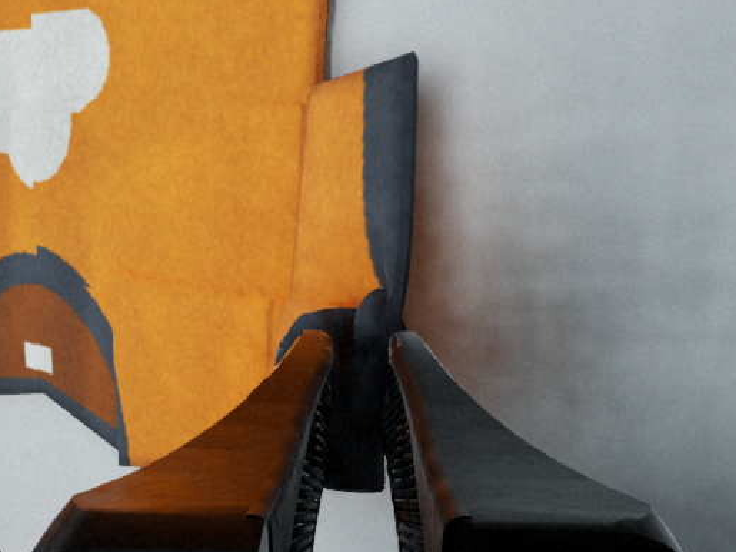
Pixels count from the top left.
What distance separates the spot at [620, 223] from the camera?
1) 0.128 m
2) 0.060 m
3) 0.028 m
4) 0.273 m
1) 0.128 m
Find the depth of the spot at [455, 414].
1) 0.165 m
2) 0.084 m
2) 0.084 m
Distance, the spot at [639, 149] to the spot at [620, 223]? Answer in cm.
1.7 cm
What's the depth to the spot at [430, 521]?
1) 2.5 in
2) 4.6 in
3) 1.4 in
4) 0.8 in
1) 2.5 in
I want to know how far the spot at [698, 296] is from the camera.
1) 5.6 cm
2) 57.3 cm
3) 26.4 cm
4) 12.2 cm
4) 12.2 cm
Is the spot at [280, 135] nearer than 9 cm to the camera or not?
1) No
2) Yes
1) No
